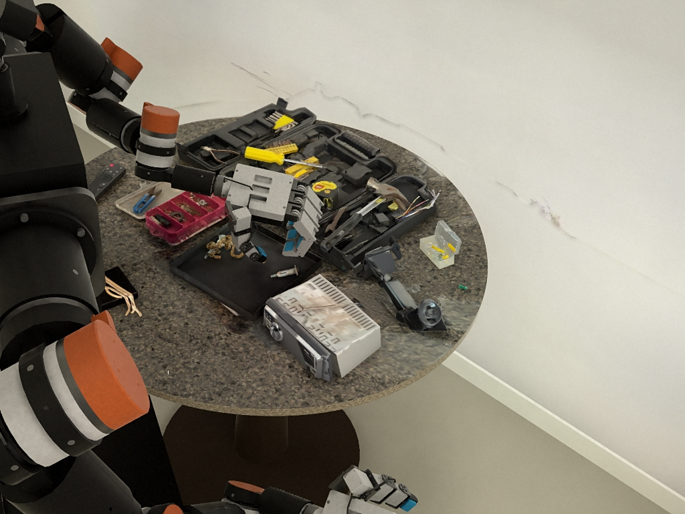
- Distance, the spot at pixel column 130, row 158 to the silver car radio at column 322, row 332? Say it as you would aloud.
- Seventy-five centimetres.
- Tell me the distance between the black phone mount at column 410, row 312 and the spot at pixel column 234, row 166. Say it as you would aloud.
- Fifty-eight centimetres.
- Okay, the spot at pixel column 234, row 166 versus the black phone mount at column 410, row 312: which one's closer to the camera?
- The black phone mount at column 410, row 312.
